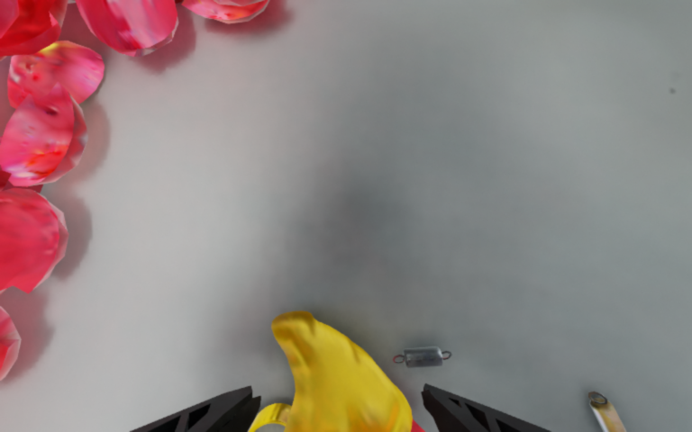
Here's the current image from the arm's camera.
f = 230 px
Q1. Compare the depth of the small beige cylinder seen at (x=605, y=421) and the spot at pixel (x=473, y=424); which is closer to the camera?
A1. The spot at pixel (x=473, y=424).

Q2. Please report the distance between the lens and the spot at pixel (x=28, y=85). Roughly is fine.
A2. 0.11 m.

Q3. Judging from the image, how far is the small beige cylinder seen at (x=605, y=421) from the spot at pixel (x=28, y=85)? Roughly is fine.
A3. 0.30 m.

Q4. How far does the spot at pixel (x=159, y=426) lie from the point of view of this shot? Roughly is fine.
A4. 0.06 m.

